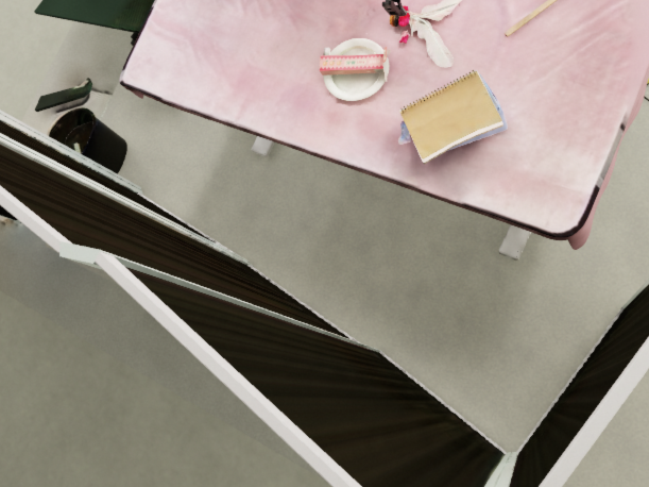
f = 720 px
How far are the brown spiral notebook near (459, 101) and the white plate near (369, 81) from each other? No need to be exact.
Answer: 0.3 metres.
So which is further, the red white feathered ornament near (427, 33) or point (147, 271)?
Answer: The red white feathered ornament near (427, 33).
Camera-to-white plate near (369, 81) range? No need to be exact.
Answer: 1.9 metres.
what depth is point (136, 71) at
No need to be exact.
Answer: 2.1 metres.
